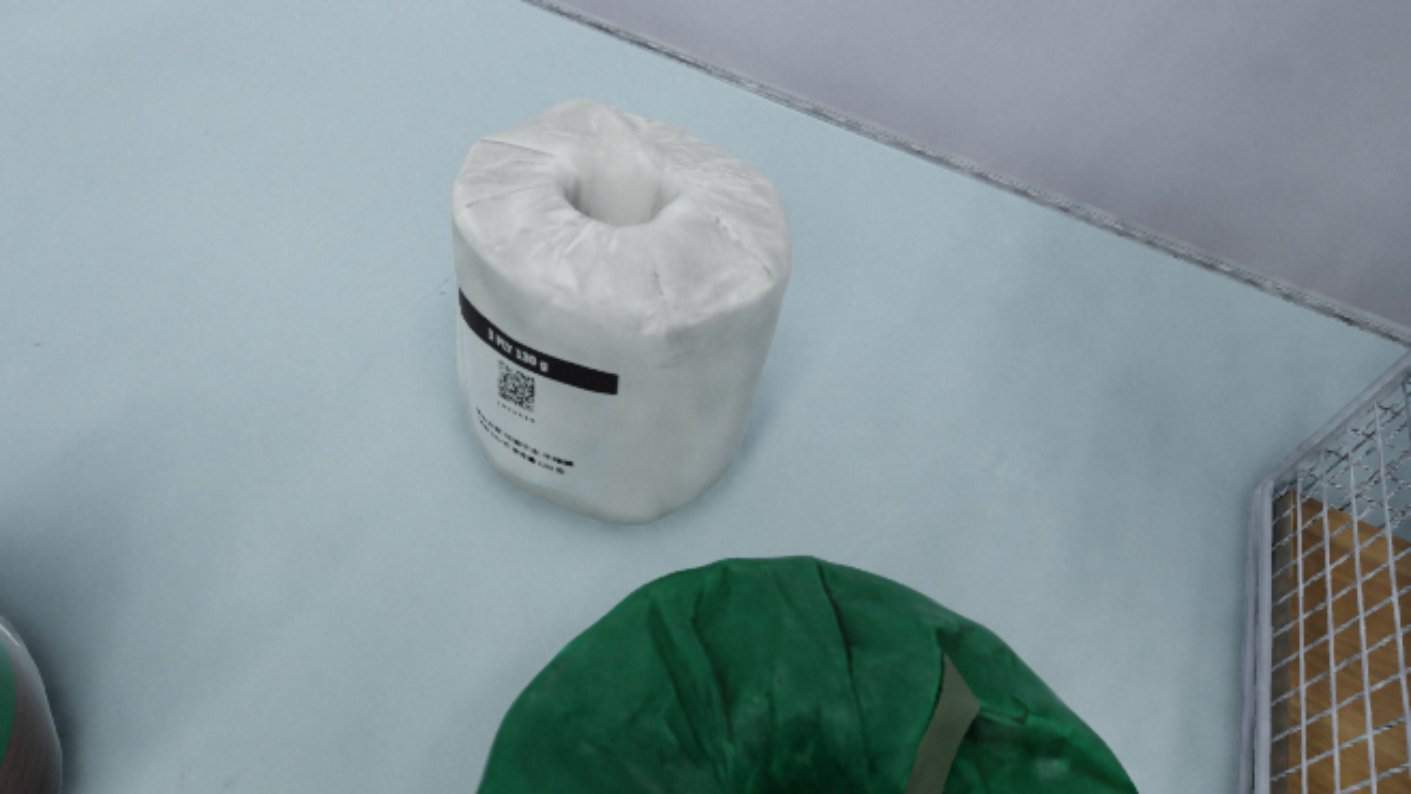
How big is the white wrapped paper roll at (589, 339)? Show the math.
Real span ≈ 13.8 cm
Opposite edges: (543, 499), (655, 118)
Span in pixels = sqrt((655 - 543)^2 + (499 - 118)^2) = 397 px
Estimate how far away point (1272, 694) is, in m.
0.269
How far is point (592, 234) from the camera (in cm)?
23.7
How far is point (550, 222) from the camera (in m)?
0.239
